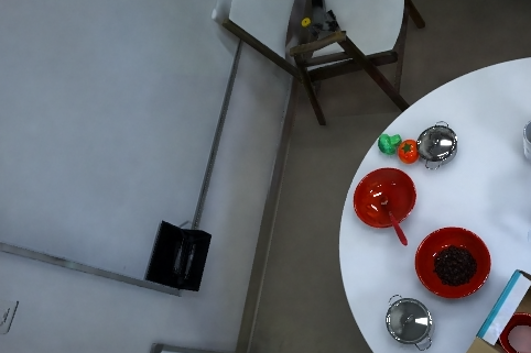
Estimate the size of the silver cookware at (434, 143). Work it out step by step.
Physical size ~ 9.8 cm
Edge pixels: (416, 143), (457, 143)
Size in the image = 457 - 416 = 41 px
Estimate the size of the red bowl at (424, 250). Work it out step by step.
Physical size ~ 16.0 cm
Edge pixels: (415, 262), (491, 262)
Size in the image = 491 - 415 = 76 px
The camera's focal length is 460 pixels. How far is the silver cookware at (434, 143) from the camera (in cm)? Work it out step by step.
Depth = focal length * physical size / size in the image = 460 * 9.8 / 41 = 110.0 cm
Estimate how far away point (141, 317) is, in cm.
151.8
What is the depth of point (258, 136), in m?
2.122
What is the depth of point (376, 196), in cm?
122.9
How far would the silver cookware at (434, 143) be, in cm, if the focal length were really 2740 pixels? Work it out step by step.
Depth = focal length * physical size / size in the image = 2740 * 9.8 / 41 = 654.9 cm
